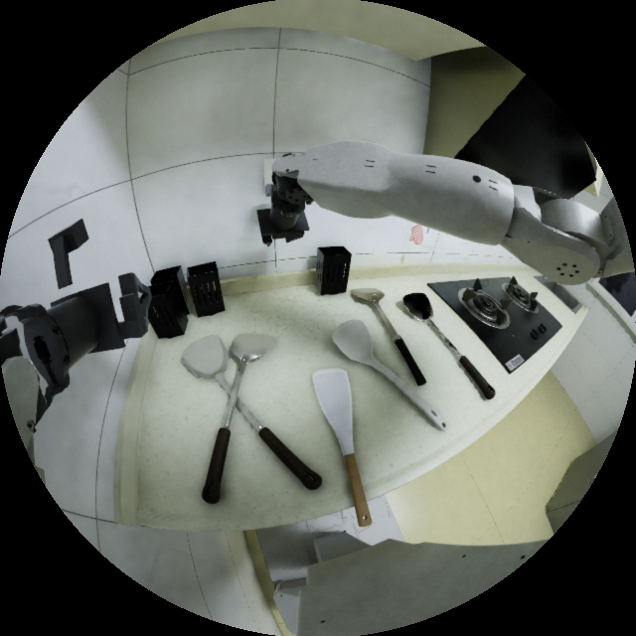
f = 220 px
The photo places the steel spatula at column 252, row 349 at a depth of 17.3 in.
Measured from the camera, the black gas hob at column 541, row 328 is 22.1 in away.
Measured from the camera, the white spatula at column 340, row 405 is 14.9 in away.
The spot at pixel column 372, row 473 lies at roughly 11.3 in from the camera.
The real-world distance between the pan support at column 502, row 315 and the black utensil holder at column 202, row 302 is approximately 35.7 in.
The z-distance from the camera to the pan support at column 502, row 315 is 21.6 in.
